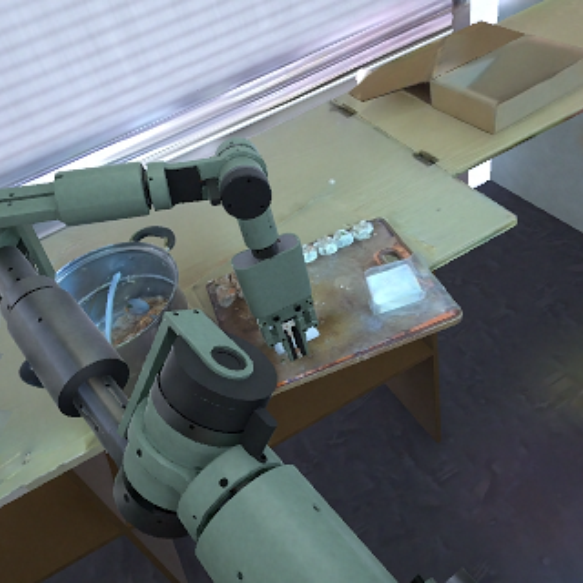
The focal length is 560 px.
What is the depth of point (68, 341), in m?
0.53
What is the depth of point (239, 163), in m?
0.62
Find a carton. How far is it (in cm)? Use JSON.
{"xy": [443, 51], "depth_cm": 143.0}
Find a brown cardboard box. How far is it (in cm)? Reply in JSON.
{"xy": [472, 101], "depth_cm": 123.8}
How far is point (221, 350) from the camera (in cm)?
42.8
